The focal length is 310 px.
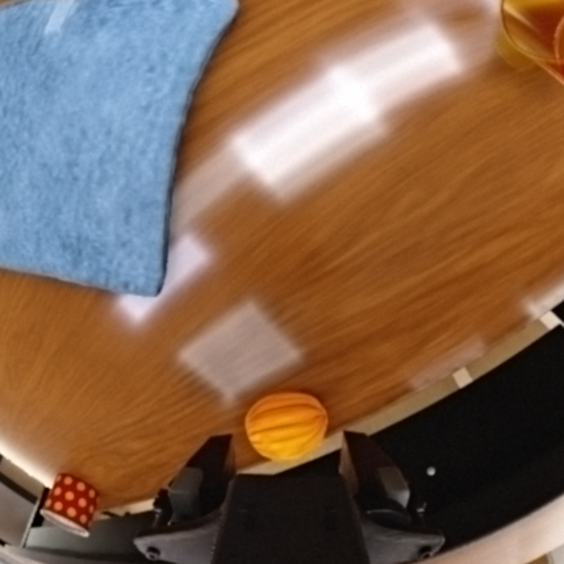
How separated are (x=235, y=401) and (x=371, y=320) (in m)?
0.098

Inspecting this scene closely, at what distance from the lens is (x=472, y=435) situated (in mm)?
167

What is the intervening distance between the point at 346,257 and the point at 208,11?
0.402 feet

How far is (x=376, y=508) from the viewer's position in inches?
2.65

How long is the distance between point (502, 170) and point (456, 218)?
37 mm

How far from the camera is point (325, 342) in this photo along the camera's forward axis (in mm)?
163

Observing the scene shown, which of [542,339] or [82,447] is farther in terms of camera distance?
[82,447]

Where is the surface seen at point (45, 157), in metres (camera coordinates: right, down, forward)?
(-0.105, -0.061, 0.104)

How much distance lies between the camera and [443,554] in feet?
0.280

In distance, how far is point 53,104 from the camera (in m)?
0.095

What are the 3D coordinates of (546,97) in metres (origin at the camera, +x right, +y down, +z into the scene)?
(0.131, -0.101, 0.098)

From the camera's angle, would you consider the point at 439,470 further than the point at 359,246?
Yes

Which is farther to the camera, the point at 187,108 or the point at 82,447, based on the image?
the point at 82,447

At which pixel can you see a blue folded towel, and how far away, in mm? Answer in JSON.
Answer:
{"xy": [53, 180], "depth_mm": 110}

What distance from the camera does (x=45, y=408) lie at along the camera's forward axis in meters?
0.196

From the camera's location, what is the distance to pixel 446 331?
0.525 ft

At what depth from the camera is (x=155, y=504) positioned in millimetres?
83

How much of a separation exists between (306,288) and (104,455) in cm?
24.7
